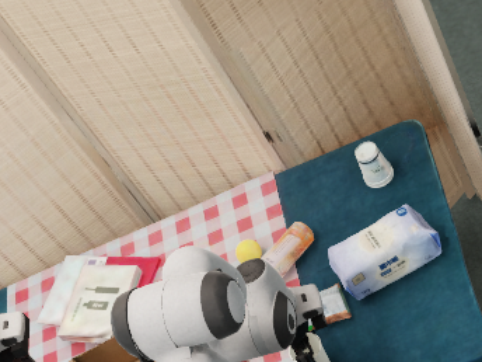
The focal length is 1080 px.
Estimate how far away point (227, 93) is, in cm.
262.9
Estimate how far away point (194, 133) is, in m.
2.790
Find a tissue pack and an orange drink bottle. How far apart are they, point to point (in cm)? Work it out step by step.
Tissue pack: at (415, 237), depth ≈ 232.9 cm
Orange drink bottle: at (300, 242), depth ≈ 252.4 cm
Difference in the image plane ≈ 23.5 cm
Depth difference = 252.4 − 232.9 = 19.5 cm
Distance = √(difference in the image plane² + depth difference²) = √(23.5² + 19.5²) = 30.5 cm
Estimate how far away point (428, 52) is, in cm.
264.5
